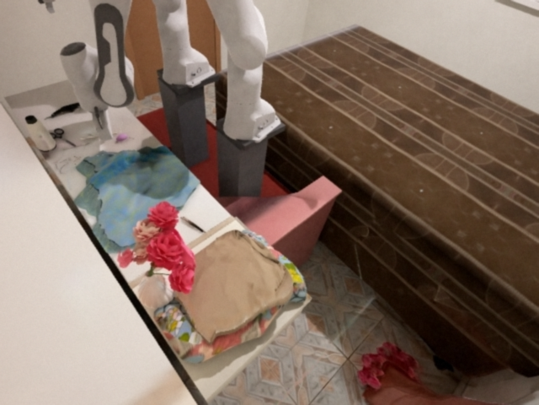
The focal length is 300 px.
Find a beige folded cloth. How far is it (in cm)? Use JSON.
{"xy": [230, 285], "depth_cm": 67.1}
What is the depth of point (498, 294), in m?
1.071
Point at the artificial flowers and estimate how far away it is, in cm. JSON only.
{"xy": [158, 243], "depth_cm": 60.0}
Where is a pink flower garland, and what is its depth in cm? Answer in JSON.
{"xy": [390, 350], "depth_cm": 156.1}
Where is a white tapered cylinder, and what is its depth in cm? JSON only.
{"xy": [40, 131], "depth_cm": 91.9}
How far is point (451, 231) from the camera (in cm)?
118.1
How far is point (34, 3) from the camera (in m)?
1.815
